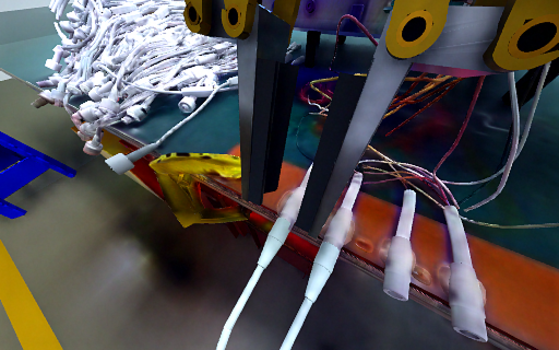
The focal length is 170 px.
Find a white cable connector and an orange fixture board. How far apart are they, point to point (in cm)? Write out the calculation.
White cable connector: pixel (270, 247), depth: about 11.1 cm
Orange fixture board: pixel (513, 291), depth: about 10.0 cm
Offset across the image: about 14.9 cm
Depth offset = 11.1 - 10.0 = 1.1 cm
Total distance = sqrt(offset across the image^2 + depth offset^2) = sqrt(14.9^2 + 1.1^2) = 14.9 cm
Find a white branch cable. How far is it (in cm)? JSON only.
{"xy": [249, 286], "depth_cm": 10.2}
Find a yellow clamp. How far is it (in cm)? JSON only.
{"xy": [167, 175], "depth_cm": 16.7}
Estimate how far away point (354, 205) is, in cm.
13.9
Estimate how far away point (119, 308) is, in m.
0.703
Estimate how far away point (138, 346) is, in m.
0.632
